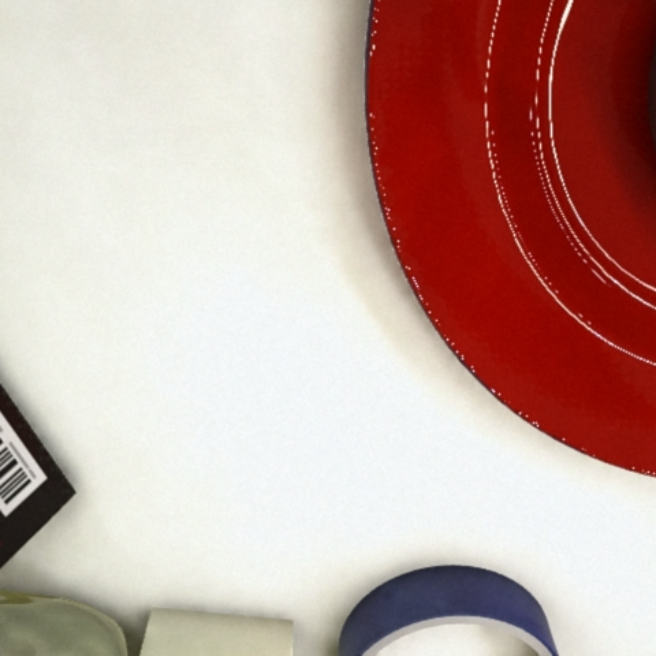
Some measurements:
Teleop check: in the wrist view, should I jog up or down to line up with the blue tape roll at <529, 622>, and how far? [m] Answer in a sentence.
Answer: Jog 0.161m down.
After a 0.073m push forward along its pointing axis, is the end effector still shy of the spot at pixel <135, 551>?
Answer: Yes
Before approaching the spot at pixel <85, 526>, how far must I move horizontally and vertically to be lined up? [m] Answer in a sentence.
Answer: Move 0.109m to the left and 0.129m down to align with the spot at pixel <85, 526>.
